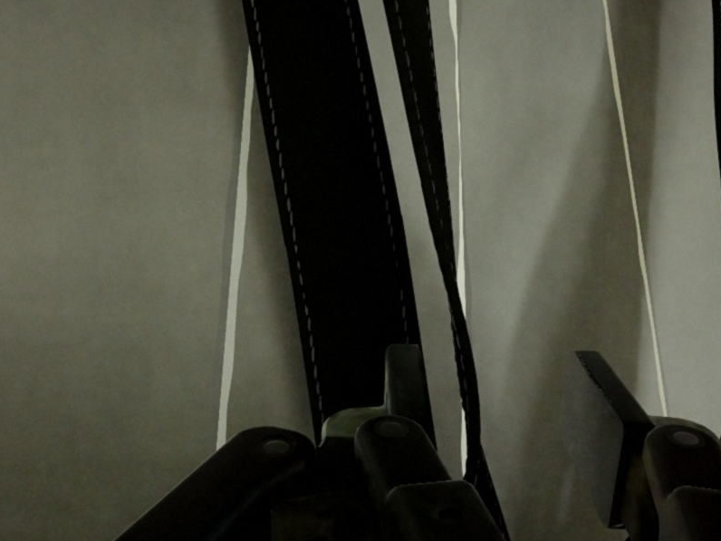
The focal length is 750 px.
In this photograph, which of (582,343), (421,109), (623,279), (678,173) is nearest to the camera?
(421,109)

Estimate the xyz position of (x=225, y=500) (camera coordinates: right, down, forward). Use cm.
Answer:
(-1.9, 3.2, 10.2)

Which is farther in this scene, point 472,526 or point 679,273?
point 679,273

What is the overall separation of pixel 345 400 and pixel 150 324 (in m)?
0.054

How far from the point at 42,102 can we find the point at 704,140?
0.893 ft

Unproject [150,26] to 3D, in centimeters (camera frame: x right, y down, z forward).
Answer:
(-6.2, -7.1, 22.3)

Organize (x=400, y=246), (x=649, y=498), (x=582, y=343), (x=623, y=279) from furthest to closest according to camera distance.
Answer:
(x=623, y=279) > (x=582, y=343) > (x=400, y=246) > (x=649, y=498)

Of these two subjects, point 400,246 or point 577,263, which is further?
point 577,263

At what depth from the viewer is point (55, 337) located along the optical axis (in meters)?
0.181

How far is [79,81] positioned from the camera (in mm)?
207

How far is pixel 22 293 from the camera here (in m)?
0.181

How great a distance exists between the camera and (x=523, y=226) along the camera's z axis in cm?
26.6

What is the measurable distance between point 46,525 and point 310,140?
11.0 centimetres

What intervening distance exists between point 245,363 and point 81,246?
0.052m

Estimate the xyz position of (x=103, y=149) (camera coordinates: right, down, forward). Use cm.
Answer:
(-6.9, -3.3, 20.3)

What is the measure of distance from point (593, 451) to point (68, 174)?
14.5 centimetres

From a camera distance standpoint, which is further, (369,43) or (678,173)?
(678,173)

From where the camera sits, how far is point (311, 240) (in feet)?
0.622

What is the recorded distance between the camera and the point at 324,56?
0.198 meters

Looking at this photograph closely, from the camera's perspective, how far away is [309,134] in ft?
0.635

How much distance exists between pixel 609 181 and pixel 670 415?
92 millimetres

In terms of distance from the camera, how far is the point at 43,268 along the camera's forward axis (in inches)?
7.30

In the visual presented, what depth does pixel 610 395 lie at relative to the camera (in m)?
0.142
